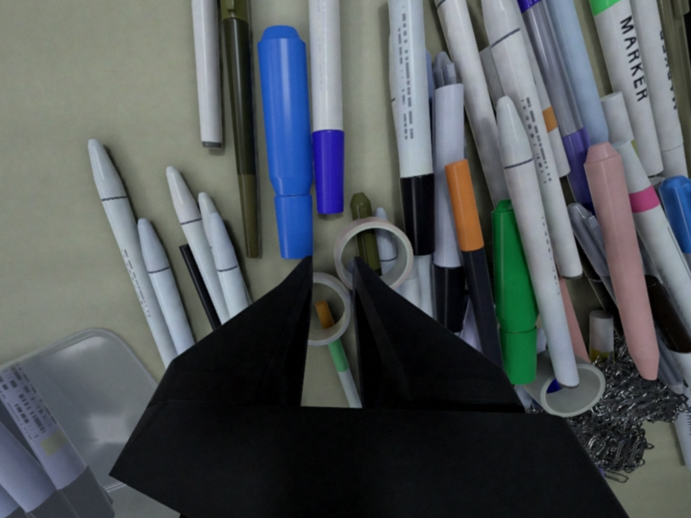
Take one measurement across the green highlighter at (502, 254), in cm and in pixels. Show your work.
Actual span ≈ 7.7 cm
Edge pixels: (491, 211), (522, 332)
Span in the image = √((522 - 491)² + (332 - 211)²) = 125 px
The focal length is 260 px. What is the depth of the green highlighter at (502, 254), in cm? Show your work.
Distance = focal length · actual span / span in the image = 260 · 7.7 / 125 = 16.0 cm
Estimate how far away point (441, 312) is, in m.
0.158
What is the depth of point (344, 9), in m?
0.134
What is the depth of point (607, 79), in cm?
14.7
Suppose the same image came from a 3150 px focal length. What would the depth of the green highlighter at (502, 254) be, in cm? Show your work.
Distance = focal length · actual span / span in the image = 3150 · 7.7 / 125 = 194.0 cm
